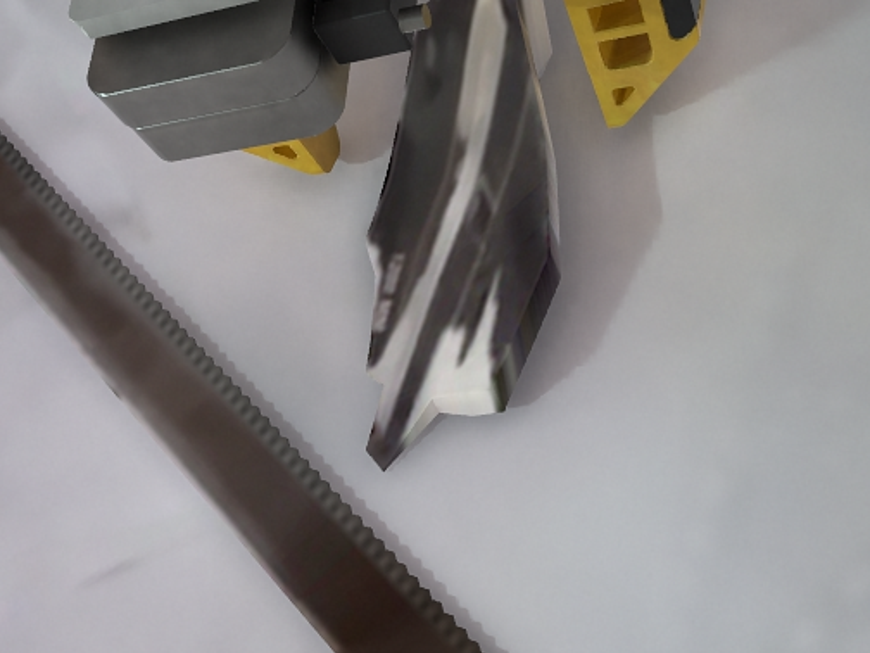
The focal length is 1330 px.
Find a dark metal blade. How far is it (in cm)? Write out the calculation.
Location: (190, 387)
Edges: (146, 430), (215, 365)
Apparent size = √((215 − 146)² + (430 − 365)²) = 95 px
Real size ≈ 2.5 cm
Depth = focal length × real size / apparent size = 1330 × 2.5 / 95 = 35.0 cm
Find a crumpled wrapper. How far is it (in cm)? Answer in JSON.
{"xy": [432, 246], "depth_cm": 32.6}
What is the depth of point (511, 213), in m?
0.316
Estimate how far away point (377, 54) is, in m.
0.233
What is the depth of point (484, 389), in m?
0.302
